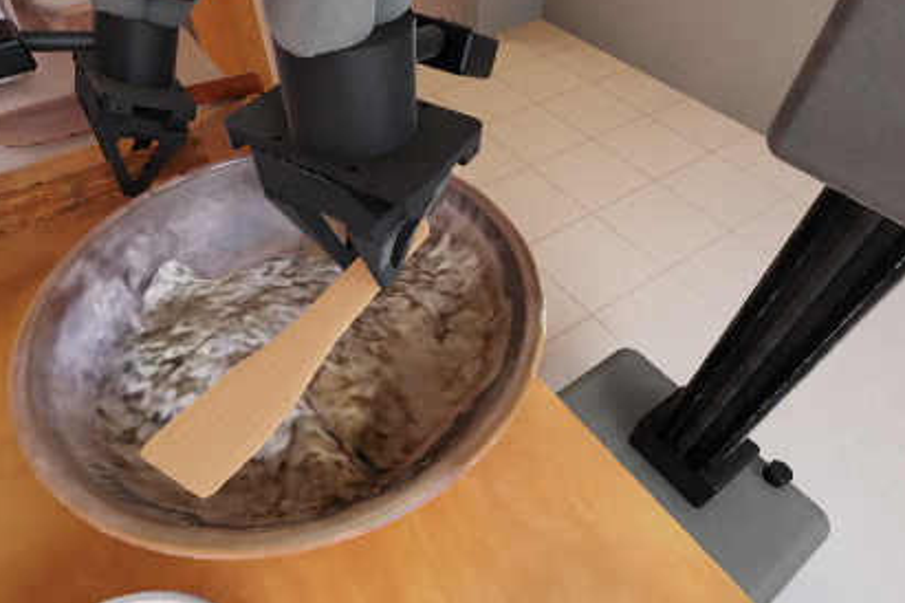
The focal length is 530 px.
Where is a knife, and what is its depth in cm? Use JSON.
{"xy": [42, 115], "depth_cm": 65.0}
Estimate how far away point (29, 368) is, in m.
0.293
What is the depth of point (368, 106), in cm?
20.7
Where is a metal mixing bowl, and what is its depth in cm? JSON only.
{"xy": [62, 362], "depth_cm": 31.9}
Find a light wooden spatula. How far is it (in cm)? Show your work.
Position in the image: (225, 421)
Opposite edges: (169, 477), (378, 287)
Apparent size = √((378 − 169)² + (477 − 287)²) = 282 px
Real size ≈ 13.8 cm
Depth = focal length × real size ÷ apparent size = 530 × 13.8 ÷ 282 = 25.9 cm
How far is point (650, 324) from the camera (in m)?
1.412
